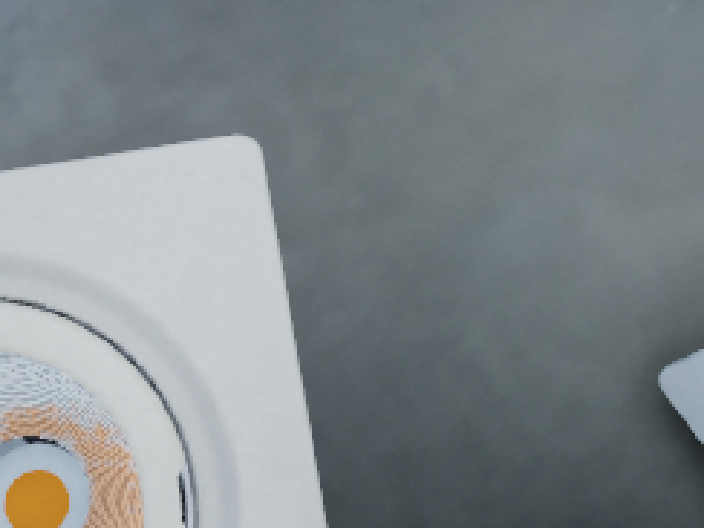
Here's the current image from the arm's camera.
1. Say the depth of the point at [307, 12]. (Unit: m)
Estimated at 0.320 m.
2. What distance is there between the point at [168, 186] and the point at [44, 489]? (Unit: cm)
Straight line: 8.6 cm.
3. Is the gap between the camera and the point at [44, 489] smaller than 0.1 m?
no
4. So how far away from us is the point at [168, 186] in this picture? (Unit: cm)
The camera is 21.7 cm from the point at [168, 186].
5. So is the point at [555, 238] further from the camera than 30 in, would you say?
no
